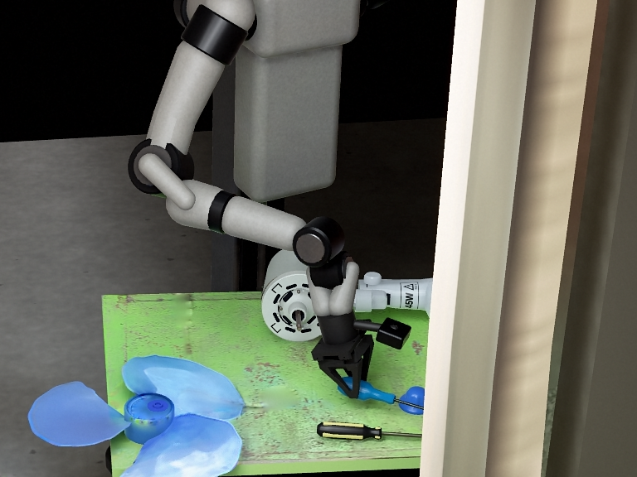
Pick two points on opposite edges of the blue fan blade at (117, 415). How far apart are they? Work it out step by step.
Actual size: about 32.2 cm
Edges: (28, 415), (240, 415)
Size in pixels = 240 - 28 = 212 px
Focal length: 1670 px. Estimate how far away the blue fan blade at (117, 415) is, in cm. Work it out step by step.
Depth = focal length * actual size / size in pixels = 1670 * 32.2 / 212 = 253.7 cm
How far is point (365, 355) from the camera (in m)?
2.565
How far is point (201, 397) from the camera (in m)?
2.590
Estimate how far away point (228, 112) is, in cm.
294.0
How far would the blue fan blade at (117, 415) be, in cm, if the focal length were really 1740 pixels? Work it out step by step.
Depth = focal length * actual size / size in pixels = 1740 * 32.2 / 212 = 264.3 cm
